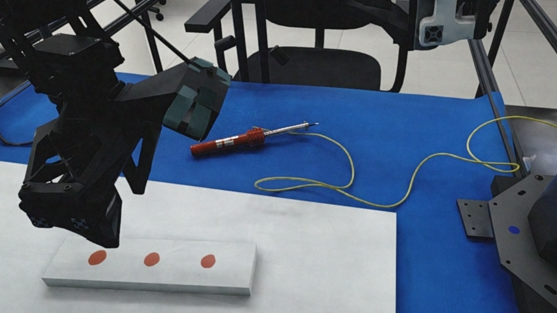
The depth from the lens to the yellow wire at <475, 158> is 20.7 inches.
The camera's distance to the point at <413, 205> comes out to 19.8 inches.
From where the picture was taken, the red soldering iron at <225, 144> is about 23.5 inches away.
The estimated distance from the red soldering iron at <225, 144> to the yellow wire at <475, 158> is 13.9 inches.
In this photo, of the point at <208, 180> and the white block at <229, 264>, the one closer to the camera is the white block at <229, 264>.
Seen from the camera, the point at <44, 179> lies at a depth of 11.3 inches.
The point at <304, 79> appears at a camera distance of 50.4 inches.
